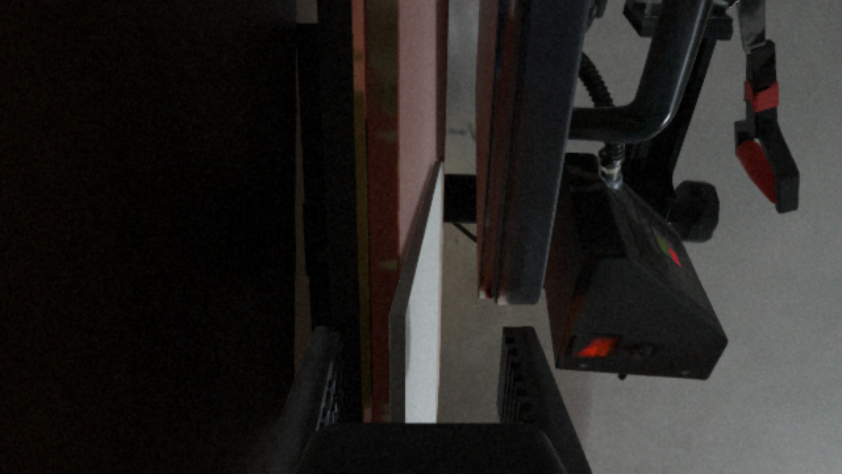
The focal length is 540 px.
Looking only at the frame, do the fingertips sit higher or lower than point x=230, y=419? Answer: higher
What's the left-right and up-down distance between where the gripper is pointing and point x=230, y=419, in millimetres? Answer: left 103 mm and down 134 mm
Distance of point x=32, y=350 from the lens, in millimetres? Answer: 150 mm
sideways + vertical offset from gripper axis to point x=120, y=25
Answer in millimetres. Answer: left 103 mm and up 66 mm
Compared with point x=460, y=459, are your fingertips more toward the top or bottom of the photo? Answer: top
